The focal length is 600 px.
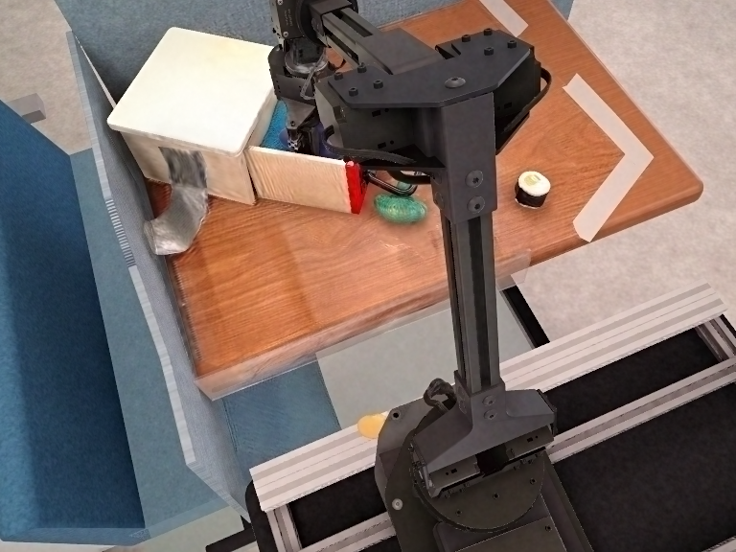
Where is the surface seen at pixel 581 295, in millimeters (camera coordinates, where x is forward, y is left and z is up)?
(1328, -475, -44)

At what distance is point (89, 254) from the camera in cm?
88.8

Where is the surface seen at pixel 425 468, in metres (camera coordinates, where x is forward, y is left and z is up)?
(0.392, -0.038, -0.127)

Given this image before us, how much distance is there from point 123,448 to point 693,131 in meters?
1.499

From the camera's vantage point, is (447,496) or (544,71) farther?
(447,496)

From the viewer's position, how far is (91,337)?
78.7 cm

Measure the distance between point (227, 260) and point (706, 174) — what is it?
4.250 ft

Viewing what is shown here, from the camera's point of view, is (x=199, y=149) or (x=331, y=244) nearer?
(x=199, y=149)

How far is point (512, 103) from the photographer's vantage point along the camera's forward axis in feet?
0.944

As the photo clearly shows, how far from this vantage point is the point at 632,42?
5.512 ft

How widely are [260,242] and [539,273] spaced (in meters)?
0.868

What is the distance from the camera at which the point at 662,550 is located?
53.0 cm

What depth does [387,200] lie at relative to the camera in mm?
645

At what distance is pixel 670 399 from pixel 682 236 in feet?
3.152

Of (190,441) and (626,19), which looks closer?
(190,441)

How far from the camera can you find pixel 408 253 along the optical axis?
2.099 feet

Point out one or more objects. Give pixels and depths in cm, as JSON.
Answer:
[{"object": "green toy broccoli", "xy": [392, 204], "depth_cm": 63.8}, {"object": "drawer cabinet", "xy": [190, 82], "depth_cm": 63.4}]

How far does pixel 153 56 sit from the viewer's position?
656mm
